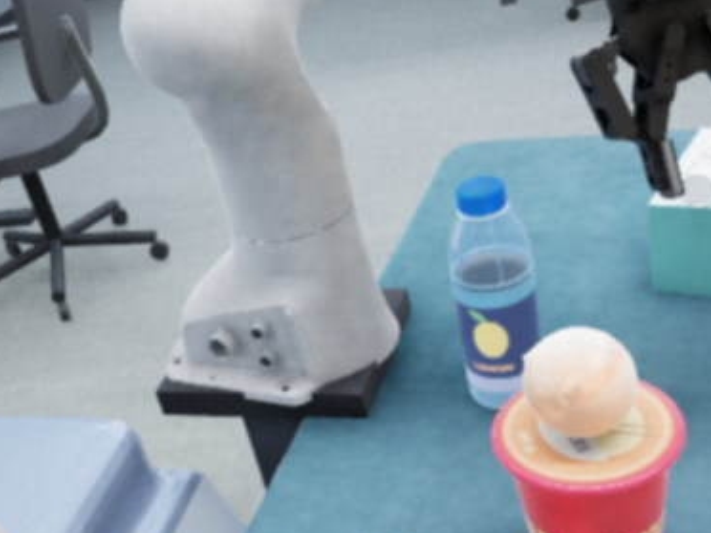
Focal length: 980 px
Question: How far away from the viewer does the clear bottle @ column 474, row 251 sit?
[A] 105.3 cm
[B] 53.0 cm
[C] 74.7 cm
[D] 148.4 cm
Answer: C

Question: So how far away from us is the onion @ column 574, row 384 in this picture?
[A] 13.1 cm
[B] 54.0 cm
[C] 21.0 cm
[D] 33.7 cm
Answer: B

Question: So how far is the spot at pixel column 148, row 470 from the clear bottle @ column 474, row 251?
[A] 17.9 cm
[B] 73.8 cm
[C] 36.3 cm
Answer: C

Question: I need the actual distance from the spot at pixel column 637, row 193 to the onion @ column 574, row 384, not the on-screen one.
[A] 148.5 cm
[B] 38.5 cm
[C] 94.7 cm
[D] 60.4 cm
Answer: D

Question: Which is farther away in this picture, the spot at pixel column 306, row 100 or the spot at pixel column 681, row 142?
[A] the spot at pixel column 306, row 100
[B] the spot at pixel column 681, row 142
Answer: B

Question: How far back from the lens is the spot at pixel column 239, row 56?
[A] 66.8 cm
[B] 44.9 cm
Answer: A

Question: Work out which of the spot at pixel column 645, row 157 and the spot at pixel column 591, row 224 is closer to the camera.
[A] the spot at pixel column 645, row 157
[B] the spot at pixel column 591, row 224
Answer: A

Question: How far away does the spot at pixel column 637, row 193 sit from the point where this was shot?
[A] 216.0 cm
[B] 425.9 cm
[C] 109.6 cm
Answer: C

